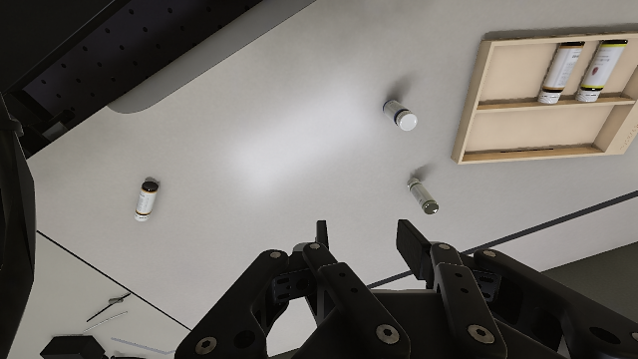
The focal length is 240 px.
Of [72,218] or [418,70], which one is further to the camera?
[72,218]

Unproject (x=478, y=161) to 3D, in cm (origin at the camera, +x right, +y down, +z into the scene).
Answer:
(26.4, -3.0, 39.0)

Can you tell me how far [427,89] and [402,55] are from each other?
0.212ft

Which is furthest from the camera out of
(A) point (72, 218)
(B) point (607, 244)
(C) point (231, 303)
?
(B) point (607, 244)

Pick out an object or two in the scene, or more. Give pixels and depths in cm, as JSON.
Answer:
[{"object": "white bottle", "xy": [147, 196], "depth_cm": 40.2}]

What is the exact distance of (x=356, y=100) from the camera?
1.178ft

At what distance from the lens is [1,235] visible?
7.0 centimetres

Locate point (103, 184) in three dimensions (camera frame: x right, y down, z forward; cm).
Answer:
(-37.8, 1.0, 41.4)

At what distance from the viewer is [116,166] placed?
397 millimetres

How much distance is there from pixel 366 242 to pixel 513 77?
0.379m

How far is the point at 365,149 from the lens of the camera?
400 mm

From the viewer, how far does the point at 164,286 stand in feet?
1.830

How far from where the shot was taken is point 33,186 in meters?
0.076

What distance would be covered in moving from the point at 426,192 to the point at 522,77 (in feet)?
0.711

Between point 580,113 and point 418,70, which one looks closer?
point 418,70

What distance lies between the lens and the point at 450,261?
0.342 ft

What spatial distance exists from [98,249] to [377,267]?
60.1cm

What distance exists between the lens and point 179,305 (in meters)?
0.597
